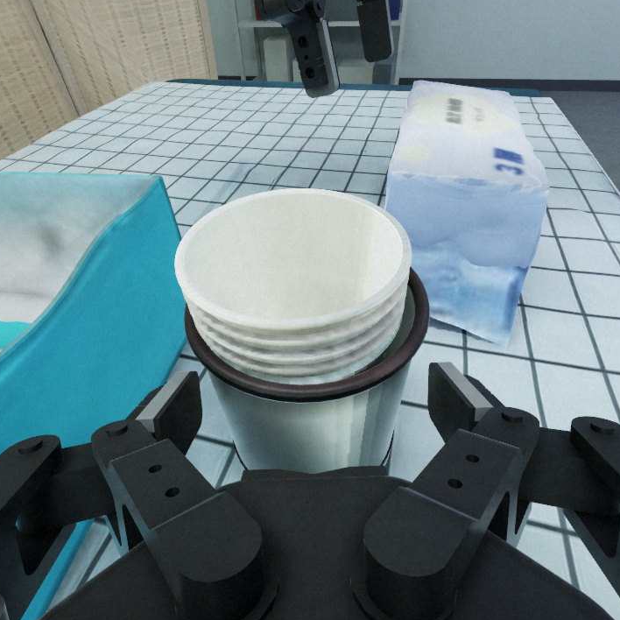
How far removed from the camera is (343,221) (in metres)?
0.147

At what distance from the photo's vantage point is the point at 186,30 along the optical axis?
3.606ft

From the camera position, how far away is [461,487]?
0.069 metres

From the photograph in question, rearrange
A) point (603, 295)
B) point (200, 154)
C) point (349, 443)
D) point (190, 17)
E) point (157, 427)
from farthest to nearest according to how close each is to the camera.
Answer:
point (190, 17) > point (200, 154) > point (603, 295) > point (349, 443) > point (157, 427)

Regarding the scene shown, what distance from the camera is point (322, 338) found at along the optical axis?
0.100m

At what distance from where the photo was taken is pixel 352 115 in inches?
22.22

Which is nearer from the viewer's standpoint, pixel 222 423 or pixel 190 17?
pixel 222 423

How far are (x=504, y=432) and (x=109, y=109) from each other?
2.357 feet

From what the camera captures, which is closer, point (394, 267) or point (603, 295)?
point (394, 267)

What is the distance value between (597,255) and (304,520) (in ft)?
1.087

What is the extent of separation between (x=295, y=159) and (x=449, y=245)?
0.936 feet

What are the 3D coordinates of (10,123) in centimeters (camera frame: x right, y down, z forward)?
(-57.6, -35.8, 73.2)

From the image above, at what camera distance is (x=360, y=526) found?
68 millimetres

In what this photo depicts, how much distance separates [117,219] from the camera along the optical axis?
16.9cm

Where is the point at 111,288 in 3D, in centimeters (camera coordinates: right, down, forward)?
(-8.6, -0.9, 16.8)

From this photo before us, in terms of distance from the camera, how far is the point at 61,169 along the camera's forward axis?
45.7cm

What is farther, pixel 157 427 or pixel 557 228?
pixel 557 228

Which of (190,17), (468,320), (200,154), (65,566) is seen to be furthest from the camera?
(190,17)

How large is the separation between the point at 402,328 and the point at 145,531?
0.123 meters

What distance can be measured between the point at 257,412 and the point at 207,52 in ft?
4.533

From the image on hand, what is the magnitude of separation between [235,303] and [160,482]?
0.300 ft

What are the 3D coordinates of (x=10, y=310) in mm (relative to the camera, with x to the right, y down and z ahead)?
(-212, 0, 274)

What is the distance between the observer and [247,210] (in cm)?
14.4
